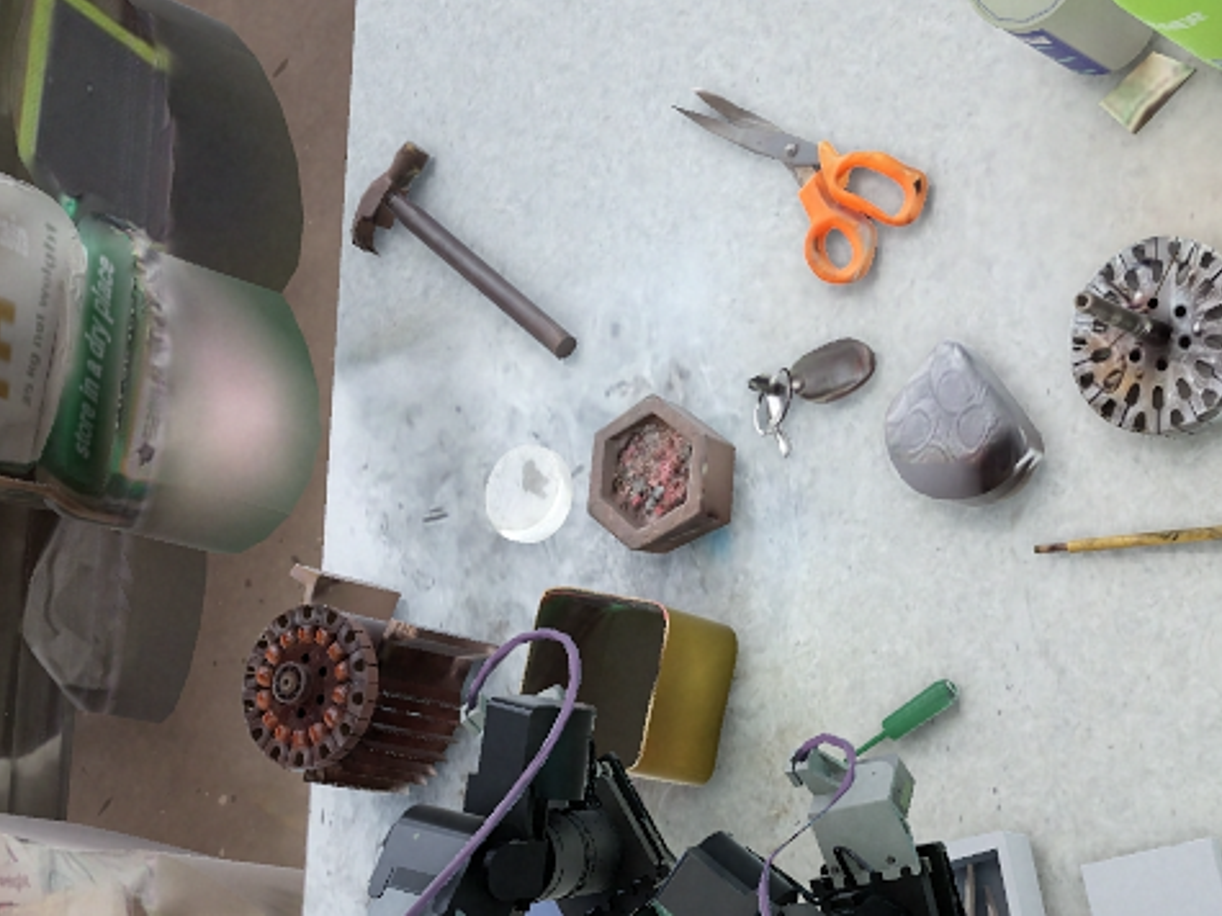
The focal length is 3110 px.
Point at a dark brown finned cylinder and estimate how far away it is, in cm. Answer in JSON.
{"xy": [405, 690], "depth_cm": 231.2}
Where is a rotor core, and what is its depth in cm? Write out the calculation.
Pixel: (1187, 292)
Opposite edges: (1167, 236), (1167, 439)
Apparent size = 439 - 236 = 203 px
Physical size ≈ 13.6 cm
Depth = focal length · physical size / apparent size = 3110 · 13.6 / 203 = 208.4 cm
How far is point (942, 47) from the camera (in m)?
2.234
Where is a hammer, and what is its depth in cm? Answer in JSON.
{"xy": [472, 266], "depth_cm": 242.5}
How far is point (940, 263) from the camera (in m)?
2.195
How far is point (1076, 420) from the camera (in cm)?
210.2
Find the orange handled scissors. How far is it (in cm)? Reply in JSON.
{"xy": [847, 219], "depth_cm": 223.6}
